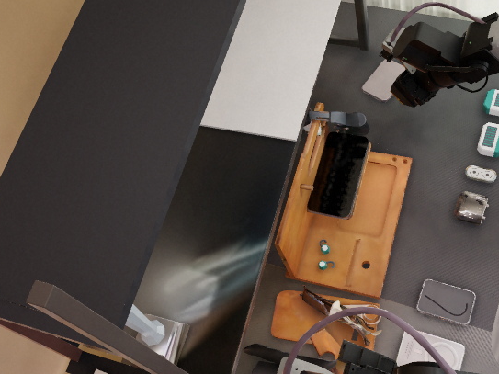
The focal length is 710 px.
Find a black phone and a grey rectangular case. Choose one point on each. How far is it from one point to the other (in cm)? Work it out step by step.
Black phone: pixel (338, 199), depth ≈ 123.7 cm
Grey rectangular case: pixel (456, 310), depth ≈ 118.1 cm
Gap in the image plane ≈ 26.3 cm
Depth gap = 123.7 - 118.1 = 5.6 cm
Straight-line distance = √(gap in the image plane² + depth gap²) = √(26.3² + 5.6²) = 26.9 cm
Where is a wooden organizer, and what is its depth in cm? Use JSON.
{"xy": [293, 246], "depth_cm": 120.8}
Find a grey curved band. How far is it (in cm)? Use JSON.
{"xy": [354, 121], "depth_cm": 122.7}
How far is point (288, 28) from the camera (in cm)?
121.5
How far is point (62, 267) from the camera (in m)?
0.75
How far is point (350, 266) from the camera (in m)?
1.25
